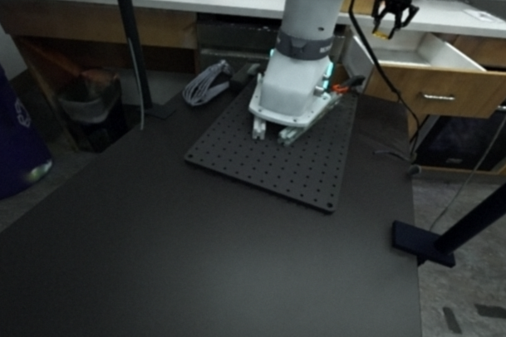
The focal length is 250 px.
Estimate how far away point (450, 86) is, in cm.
80.0
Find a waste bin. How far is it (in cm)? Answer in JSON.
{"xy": [85, 107], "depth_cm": 134.3}
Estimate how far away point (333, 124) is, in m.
0.626
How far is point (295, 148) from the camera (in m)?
0.551
